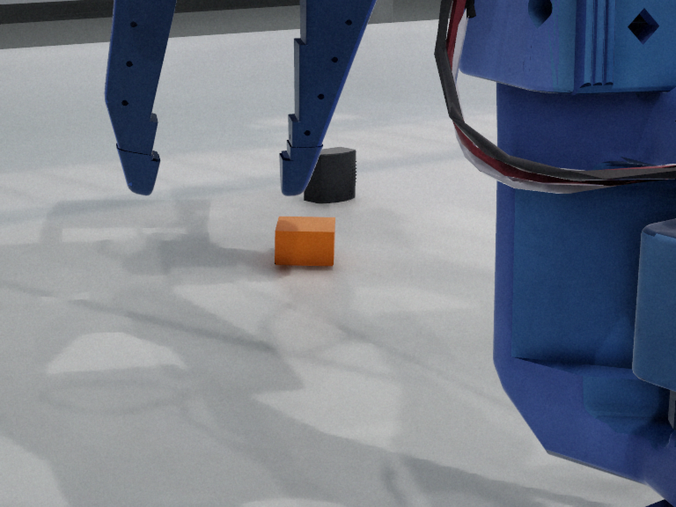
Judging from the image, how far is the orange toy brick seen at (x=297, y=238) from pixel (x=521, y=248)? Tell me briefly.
~23.0cm

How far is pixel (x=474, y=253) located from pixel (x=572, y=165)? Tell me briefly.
Around 26.3cm.

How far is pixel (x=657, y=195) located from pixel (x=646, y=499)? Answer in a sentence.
My estimate is 8.3cm.

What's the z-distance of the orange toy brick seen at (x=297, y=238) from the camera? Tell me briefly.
Estimated at 50.2cm.

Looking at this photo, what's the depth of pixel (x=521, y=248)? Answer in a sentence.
The depth is 27.5cm.

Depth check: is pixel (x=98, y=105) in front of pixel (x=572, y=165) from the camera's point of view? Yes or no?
No.

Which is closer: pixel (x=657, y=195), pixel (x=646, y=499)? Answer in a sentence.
It looks like pixel (x=657, y=195) is nearer.

